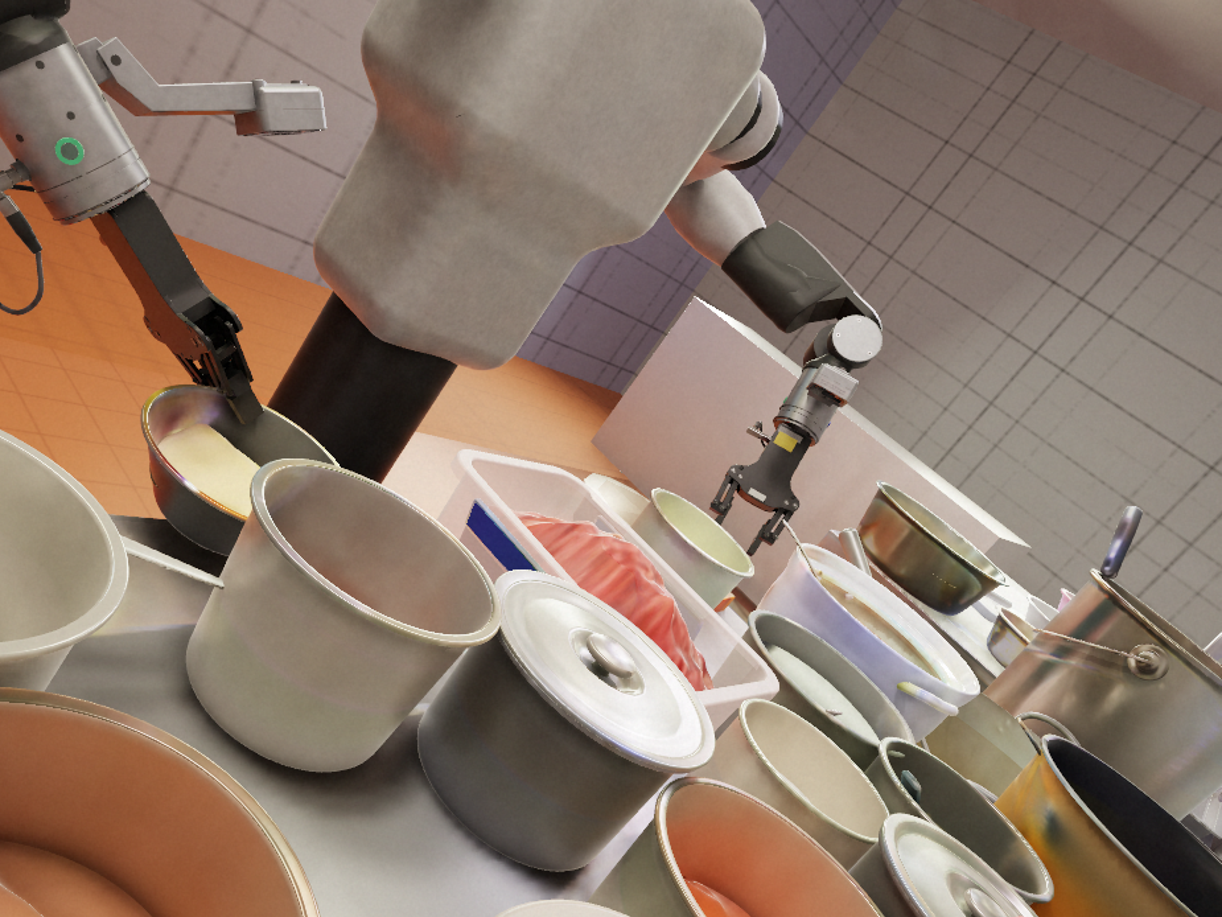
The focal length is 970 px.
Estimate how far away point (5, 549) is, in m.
0.375
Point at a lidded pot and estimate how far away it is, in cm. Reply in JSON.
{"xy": [513, 731], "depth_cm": 47.8}
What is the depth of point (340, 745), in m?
0.457
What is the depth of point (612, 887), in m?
0.470
